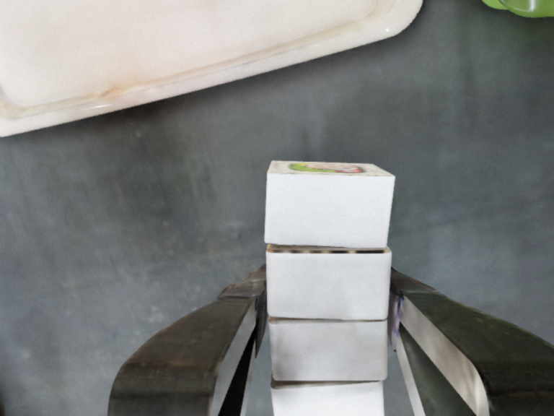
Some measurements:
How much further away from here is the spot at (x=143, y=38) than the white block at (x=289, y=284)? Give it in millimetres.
By about 61 mm.
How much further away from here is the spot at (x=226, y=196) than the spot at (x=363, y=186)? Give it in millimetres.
By about 86 mm.
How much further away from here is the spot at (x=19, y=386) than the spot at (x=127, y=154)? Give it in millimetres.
By about 36 mm.
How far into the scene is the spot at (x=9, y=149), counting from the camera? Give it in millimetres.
About 191 mm from the camera.
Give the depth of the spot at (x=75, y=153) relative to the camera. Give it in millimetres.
Roughly 190 mm.
